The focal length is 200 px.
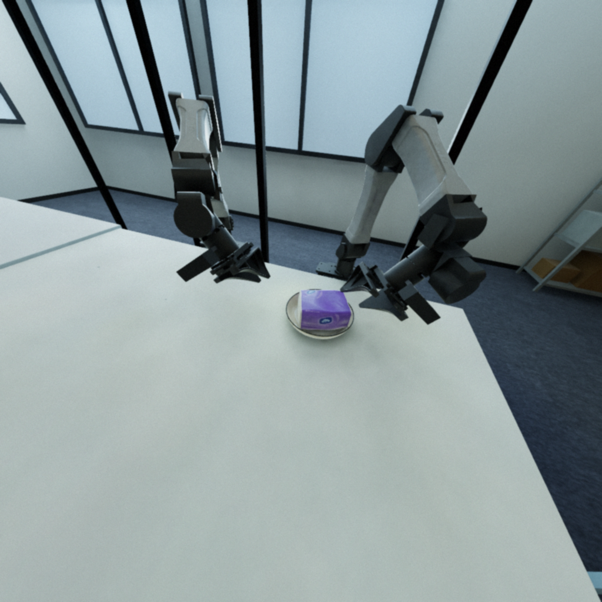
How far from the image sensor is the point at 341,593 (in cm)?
22.7

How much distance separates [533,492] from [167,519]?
1.744 ft

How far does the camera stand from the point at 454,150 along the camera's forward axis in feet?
3.282

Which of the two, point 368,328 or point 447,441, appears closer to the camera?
point 447,441

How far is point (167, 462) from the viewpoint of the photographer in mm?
302

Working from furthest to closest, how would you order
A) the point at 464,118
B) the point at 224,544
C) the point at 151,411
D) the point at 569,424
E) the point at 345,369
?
the point at 569,424 → the point at 464,118 → the point at 345,369 → the point at 151,411 → the point at 224,544

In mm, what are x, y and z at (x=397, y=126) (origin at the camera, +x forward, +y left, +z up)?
(379, -183, 330)

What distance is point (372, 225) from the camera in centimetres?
57.7

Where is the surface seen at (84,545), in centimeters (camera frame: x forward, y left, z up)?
(23.9, 25.8, -29.1)

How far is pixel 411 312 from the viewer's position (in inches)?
23.99

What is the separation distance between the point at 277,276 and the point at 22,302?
0.669m

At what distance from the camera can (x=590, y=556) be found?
0.776 metres

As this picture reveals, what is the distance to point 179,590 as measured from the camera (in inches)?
8.69

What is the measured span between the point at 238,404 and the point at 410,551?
30.7cm

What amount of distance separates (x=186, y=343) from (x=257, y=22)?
1.498 meters

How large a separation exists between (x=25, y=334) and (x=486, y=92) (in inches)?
69.66

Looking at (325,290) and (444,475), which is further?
(325,290)

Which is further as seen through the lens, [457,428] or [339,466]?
[457,428]

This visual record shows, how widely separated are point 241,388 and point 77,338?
0.398 m

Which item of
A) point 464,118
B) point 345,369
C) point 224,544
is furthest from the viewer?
point 464,118

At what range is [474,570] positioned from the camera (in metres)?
0.247

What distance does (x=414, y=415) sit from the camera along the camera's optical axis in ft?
1.251

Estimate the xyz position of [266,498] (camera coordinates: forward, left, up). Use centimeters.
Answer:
(28.1, 4.9, -27.6)
